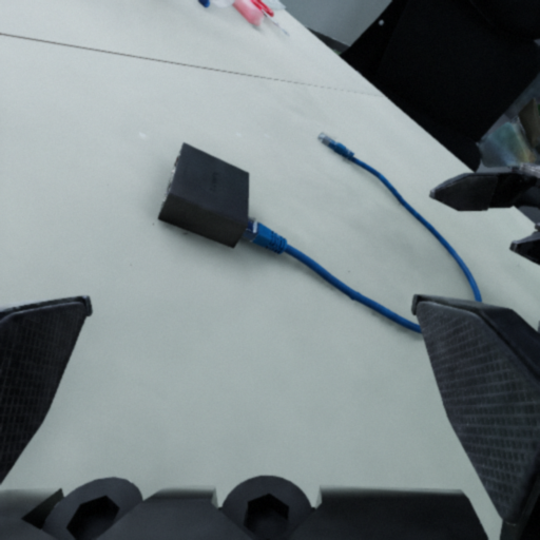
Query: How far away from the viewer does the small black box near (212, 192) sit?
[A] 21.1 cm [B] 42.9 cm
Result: A
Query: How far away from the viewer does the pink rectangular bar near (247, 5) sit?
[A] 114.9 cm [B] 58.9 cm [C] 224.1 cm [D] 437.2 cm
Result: B
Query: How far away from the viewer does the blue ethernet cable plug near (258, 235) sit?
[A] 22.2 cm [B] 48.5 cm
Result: A
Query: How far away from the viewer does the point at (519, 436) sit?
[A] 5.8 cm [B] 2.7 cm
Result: A
